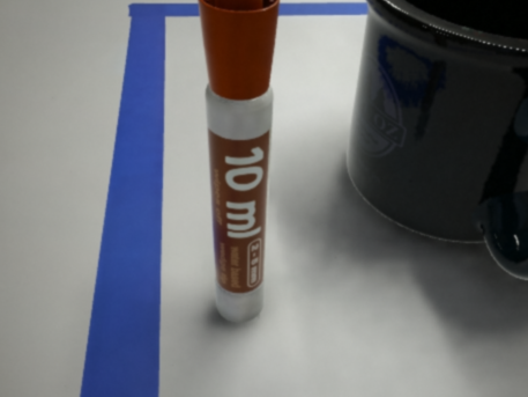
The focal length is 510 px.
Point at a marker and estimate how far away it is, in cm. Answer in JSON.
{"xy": [229, 130], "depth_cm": 12.6}
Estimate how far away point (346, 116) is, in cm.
28.5
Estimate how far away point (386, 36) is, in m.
0.18
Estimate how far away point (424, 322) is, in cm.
18.6
